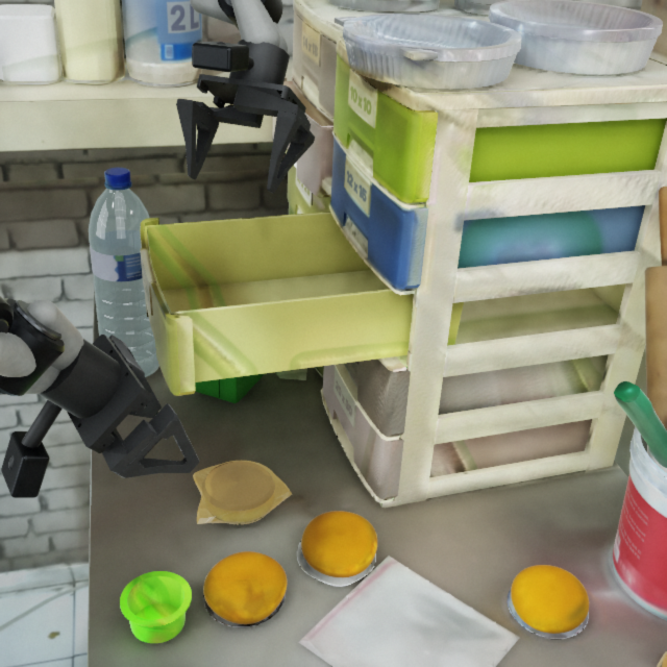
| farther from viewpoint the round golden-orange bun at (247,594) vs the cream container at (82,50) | The cream container. |
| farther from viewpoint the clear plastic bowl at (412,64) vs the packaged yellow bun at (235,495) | The packaged yellow bun. |
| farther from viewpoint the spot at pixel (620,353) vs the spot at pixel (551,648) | The spot at pixel (620,353). |
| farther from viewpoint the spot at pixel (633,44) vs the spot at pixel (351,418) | The spot at pixel (351,418). |
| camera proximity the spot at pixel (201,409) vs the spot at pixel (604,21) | The spot at pixel (604,21). |
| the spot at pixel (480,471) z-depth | 1054 mm. |
